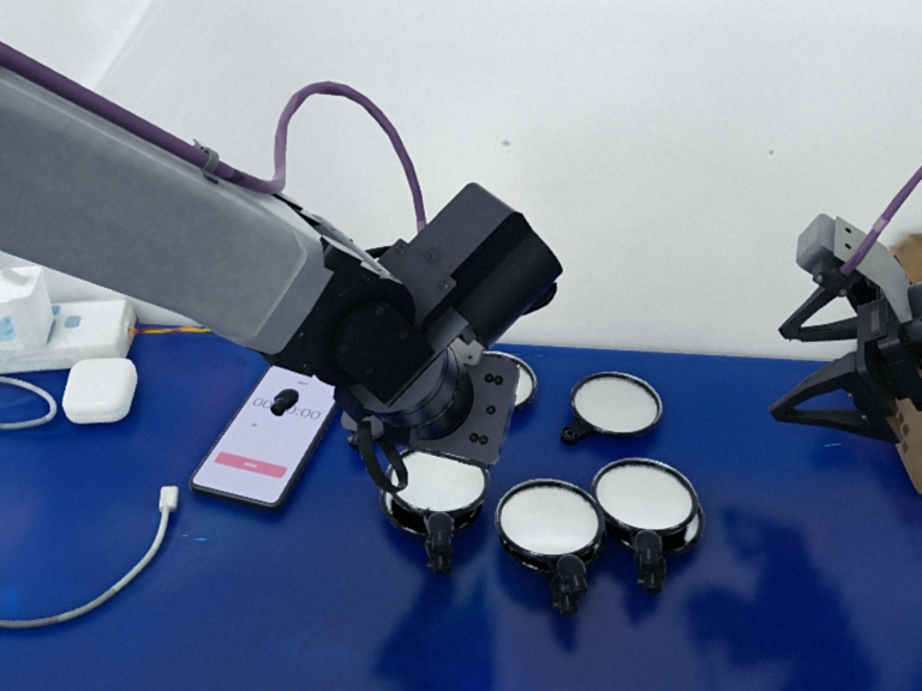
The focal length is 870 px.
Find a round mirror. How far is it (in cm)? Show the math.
Location: (605, 396)
Edges: (572, 410), (660, 399)
Apparent span = √((660 - 572)² + (410 - 399)²) = 89 px
Physical span ≈ 8.0 cm
Depth = focal length · physical span / apparent span = 870 · 8.0 / 89 = 78.2 cm
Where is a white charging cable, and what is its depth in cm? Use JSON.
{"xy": [1, 623], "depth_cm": 59.5}
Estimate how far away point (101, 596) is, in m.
0.613
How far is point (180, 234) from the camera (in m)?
0.314
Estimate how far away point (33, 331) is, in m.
0.756
